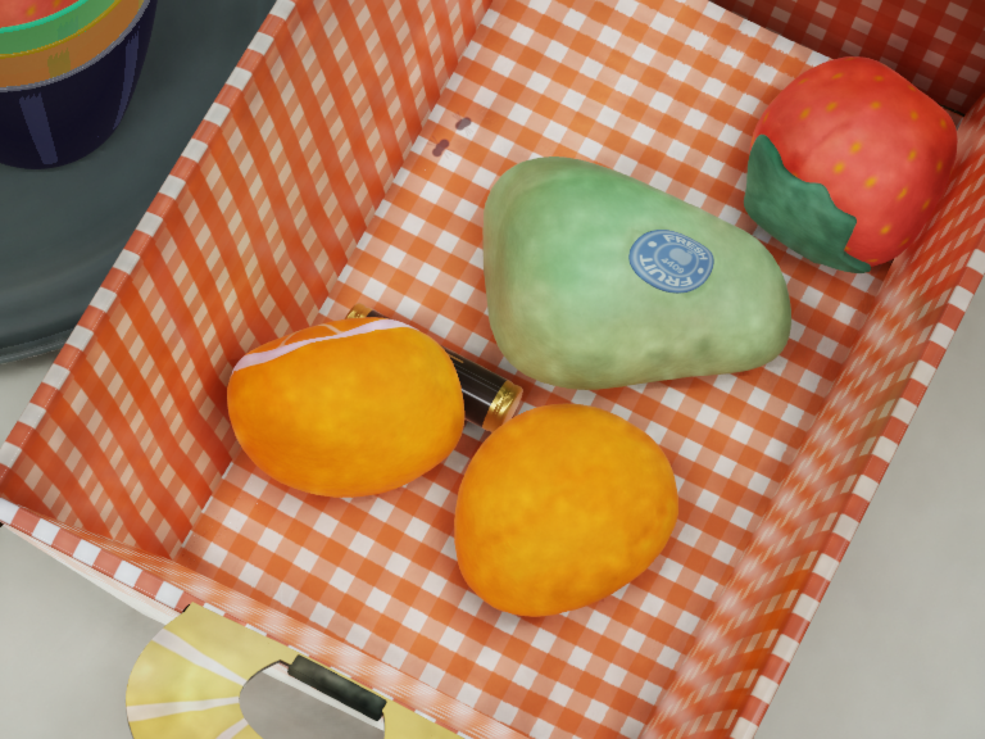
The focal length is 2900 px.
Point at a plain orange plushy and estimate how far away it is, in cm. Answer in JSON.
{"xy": [529, 534], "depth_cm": 70.8}
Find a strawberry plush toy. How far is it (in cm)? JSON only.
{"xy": [848, 153], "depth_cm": 73.5}
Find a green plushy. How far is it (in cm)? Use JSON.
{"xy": [603, 271], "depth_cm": 71.0}
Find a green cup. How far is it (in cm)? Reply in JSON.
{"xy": [53, 33], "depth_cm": 68.0}
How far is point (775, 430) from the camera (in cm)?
75.9
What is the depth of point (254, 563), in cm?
74.2
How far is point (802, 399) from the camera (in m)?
0.762
